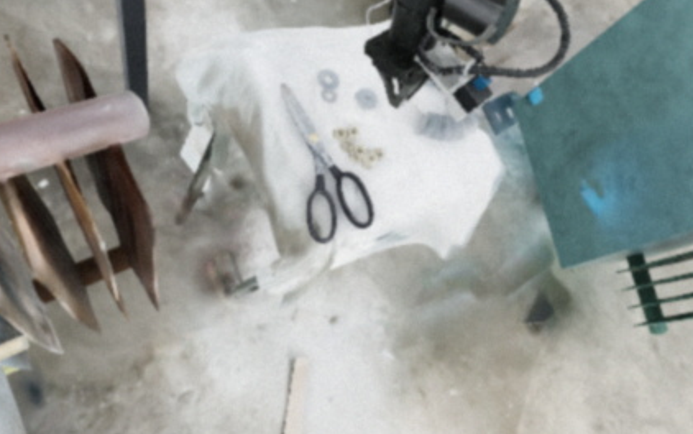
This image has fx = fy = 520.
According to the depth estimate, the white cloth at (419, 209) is 2.5 feet from the camera.
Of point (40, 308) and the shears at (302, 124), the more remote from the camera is point (40, 308).
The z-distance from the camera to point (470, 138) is 2.6 feet.
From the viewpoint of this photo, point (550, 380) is 5.1 feet away.
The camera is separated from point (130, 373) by 4.0 feet.
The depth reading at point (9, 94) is 4.3 feet.
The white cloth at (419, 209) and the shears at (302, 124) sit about 0.7 feet from each other.
